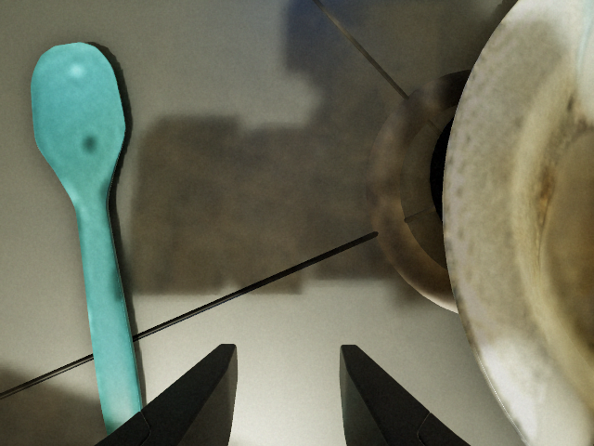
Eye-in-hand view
Pixel x=534, y=402 and the teal spoon at x=73, y=103: which of them is farther from the lens?
teal spoon at x=73, y=103
How far into the scene is pixel x=16, y=85, counting from the camera in cm? Leave out the unit.
19.7
What depth does the camera see pixel x=422, y=109 at in cm? Leave out the unit.
19.8
So how far away from us is pixel x=275, y=137 in this picture in cm? Leave out the unit.
19.6
Pixel x=204, y=248 — depth in cm? Leave out the unit.
18.9
What distance is pixel x=589, y=9 from the camera at in cm? Leave out the unit.
17.7
For this image, determine the depth of pixel x=540, y=266. Answer in cm. Leave out the unit.
17.9
Could you work out the distance between the teal spoon at x=73, y=103 and pixel x=275, y=137 in cm? Leave out the unit.
8.9
